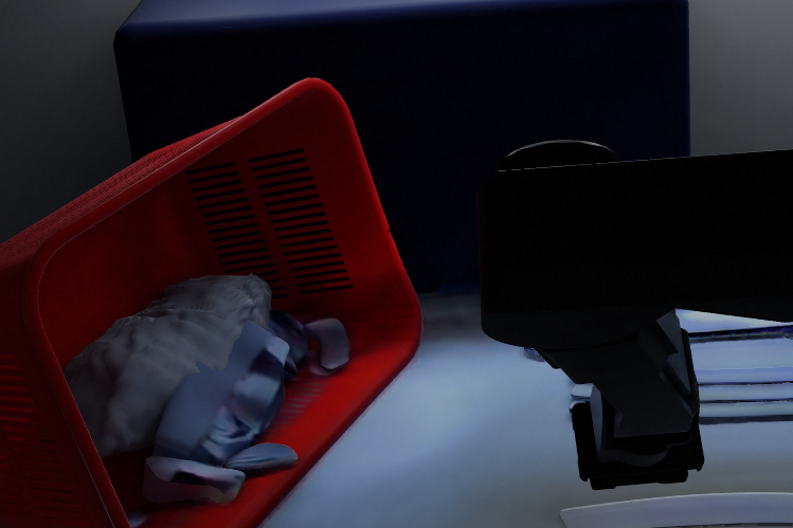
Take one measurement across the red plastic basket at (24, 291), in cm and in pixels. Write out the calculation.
Real span ~ 36.7 cm
Edges: (91, 189), (280, 501)
Span in the image = sqrt((280 - 91)**2 + (501 - 189)**2) = 365 px
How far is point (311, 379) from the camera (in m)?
1.809
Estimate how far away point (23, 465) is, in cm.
148.6
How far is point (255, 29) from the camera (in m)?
1.911
